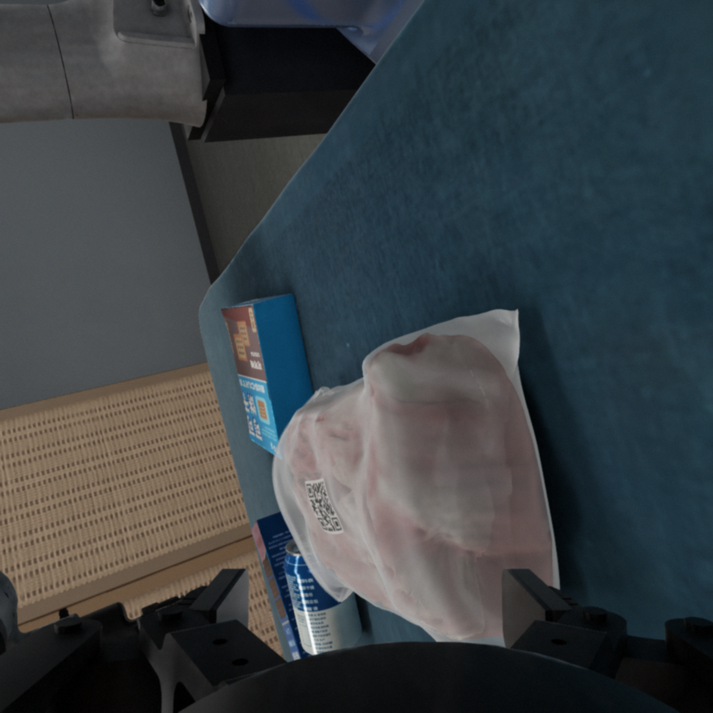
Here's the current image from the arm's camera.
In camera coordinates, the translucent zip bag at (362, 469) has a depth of 11.9 inches.
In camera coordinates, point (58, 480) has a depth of 53.2 inches.
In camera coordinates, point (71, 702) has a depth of 4.2 inches.
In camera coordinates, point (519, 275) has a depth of 10.6 inches.
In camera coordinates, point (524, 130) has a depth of 9.7 inches.
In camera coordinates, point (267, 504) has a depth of 35.3 inches.
